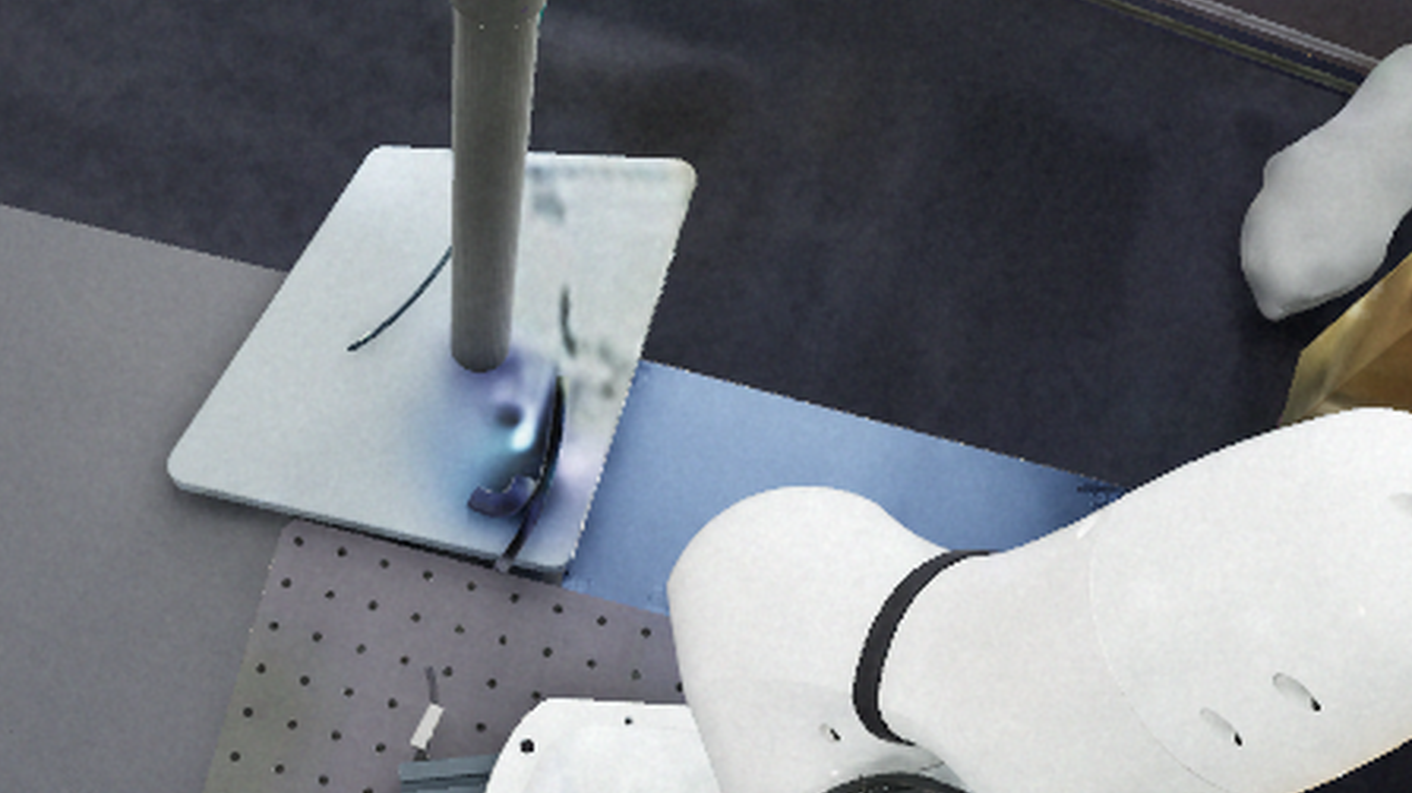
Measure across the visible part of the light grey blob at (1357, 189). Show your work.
Physical span ≈ 12.1 cm
Endpoints: (1288, 145), (1400, 217)
Span in pixels = √((1400 − 1288)² + (217 − 145)²) = 133 px
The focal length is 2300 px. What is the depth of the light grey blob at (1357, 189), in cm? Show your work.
Depth = focal length × physical span ÷ span in pixels = 2300 × 12.1 ÷ 133 = 209.2 cm
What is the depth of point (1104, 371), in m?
2.149
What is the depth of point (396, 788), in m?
1.265
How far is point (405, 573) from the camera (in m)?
1.303
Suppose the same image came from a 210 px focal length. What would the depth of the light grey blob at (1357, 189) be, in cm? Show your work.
Depth = focal length × physical span ÷ span in pixels = 210 × 12.1 ÷ 133 = 19.1 cm
